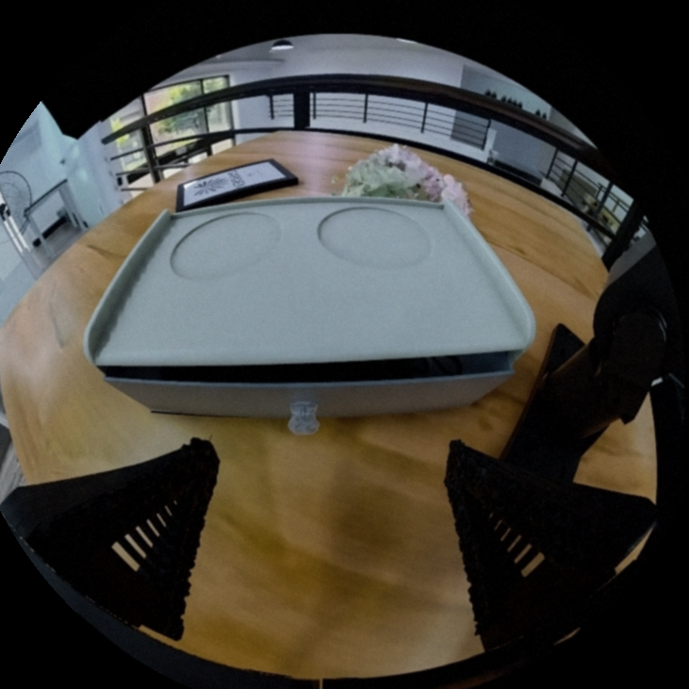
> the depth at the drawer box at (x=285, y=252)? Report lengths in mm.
Around 144 millimetres.
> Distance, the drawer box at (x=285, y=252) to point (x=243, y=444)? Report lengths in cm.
My estimate is 12.3 centimetres.
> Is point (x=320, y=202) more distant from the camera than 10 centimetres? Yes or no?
yes
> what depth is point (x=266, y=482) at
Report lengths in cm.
The camera is 14.0 centimetres from point (x=266, y=482).
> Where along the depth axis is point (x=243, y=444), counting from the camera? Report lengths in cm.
I'd estimate 15.2 centimetres.
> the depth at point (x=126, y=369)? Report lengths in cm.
The depth is 12.7 centimetres.
